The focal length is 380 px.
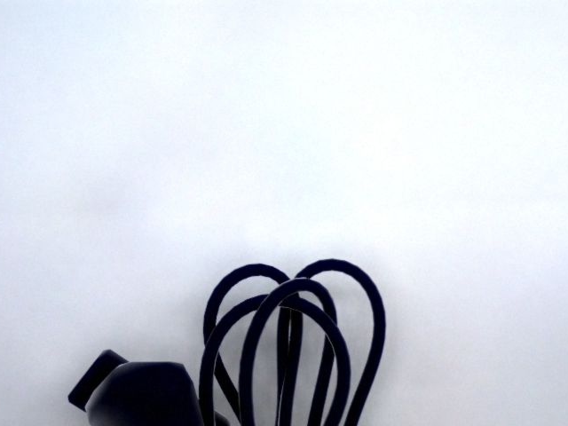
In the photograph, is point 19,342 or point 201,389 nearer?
point 201,389

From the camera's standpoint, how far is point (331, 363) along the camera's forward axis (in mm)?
85

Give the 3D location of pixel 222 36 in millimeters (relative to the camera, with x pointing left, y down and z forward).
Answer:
(18, -52, 112)

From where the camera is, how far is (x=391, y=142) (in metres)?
0.11

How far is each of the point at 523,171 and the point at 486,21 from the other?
0.05m

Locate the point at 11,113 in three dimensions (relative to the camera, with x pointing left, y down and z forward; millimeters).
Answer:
(77, -28, 104)

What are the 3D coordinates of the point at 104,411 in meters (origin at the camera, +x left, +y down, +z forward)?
(0.032, 0.036, 0.067)

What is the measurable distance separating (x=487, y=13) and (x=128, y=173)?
0.387ft

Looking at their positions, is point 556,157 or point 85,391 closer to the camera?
point 85,391

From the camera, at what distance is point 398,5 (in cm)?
11.6

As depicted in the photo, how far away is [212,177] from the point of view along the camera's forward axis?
0.10 metres

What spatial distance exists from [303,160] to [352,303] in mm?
42

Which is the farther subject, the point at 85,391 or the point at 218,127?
the point at 218,127

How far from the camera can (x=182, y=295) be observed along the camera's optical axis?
100 millimetres

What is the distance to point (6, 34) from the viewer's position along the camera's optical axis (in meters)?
0.11

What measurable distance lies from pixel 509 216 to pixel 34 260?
13.1 cm

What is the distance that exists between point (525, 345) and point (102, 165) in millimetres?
126

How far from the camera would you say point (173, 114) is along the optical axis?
107mm

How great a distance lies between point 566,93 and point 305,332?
105 mm

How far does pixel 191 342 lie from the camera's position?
3.88 inches

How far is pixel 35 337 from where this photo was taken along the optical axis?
9.6 centimetres
